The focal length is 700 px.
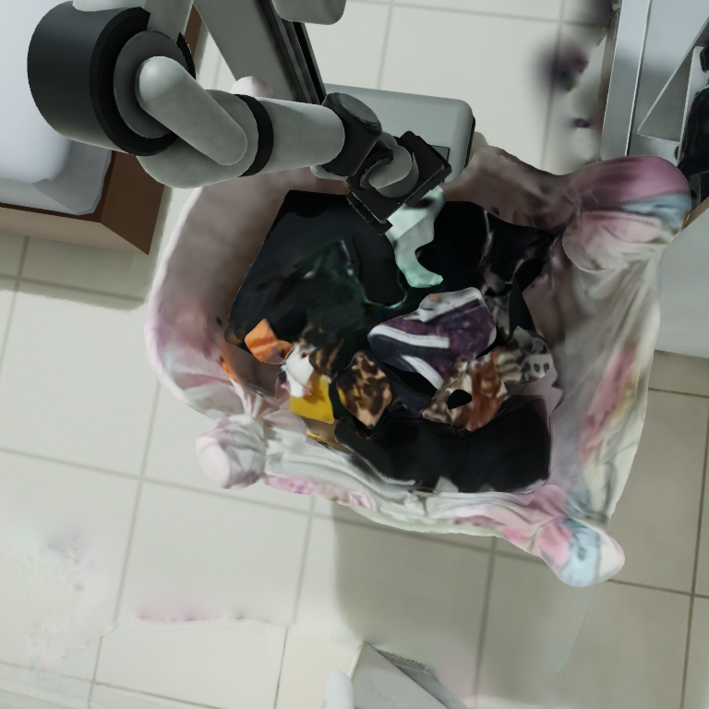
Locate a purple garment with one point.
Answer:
(438, 319)

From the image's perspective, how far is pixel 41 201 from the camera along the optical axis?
154.8 cm

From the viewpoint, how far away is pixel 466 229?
1093 mm

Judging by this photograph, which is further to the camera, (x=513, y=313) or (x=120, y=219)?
(x=120, y=219)

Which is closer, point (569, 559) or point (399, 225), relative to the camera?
point (569, 559)

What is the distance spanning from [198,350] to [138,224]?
837 mm

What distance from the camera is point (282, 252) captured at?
44.23 inches

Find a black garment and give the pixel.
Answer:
[413, 450]

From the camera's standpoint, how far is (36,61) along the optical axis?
423mm

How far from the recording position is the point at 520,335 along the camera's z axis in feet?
3.77

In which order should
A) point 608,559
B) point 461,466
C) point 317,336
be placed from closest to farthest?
point 608,559 → point 317,336 → point 461,466

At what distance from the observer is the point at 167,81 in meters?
0.42

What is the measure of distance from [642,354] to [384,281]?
0.39 metres

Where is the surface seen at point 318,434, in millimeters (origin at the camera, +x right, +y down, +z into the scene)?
(-65, 146, 1281)

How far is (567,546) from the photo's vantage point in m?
0.87

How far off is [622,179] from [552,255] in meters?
0.28

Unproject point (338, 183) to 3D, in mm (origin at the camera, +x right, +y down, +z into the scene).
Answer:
(-29, -303, 1242)

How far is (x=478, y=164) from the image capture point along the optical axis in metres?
1.17

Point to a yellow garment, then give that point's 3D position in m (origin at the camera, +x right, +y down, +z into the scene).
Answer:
(311, 401), at (-0.068, 0.074, 1.115)

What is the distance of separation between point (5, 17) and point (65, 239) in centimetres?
60.8
